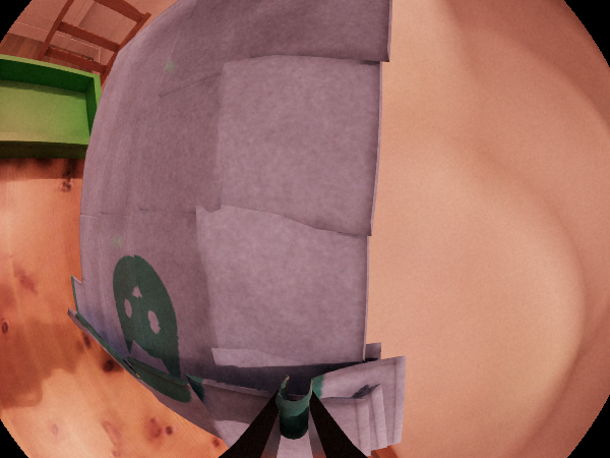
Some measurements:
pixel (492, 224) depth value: 466 mm
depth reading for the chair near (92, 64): 623 mm
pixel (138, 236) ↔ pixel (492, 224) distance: 655 mm
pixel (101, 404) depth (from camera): 205 mm
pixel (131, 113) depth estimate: 147 mm
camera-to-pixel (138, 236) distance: 137 mm
